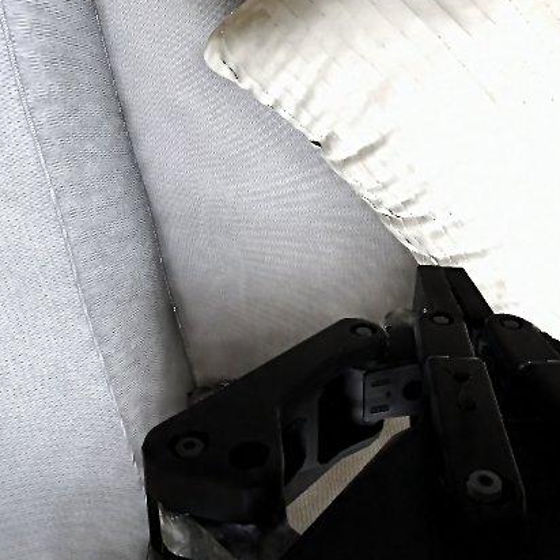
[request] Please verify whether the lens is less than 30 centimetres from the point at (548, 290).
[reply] nope
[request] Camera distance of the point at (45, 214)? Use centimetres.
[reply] Depth: 37.6 centimetres.
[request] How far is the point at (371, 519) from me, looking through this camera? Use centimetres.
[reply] 7.7 centimetres from the camera.
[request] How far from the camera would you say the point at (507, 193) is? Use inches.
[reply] Depth: 12.6 inches.
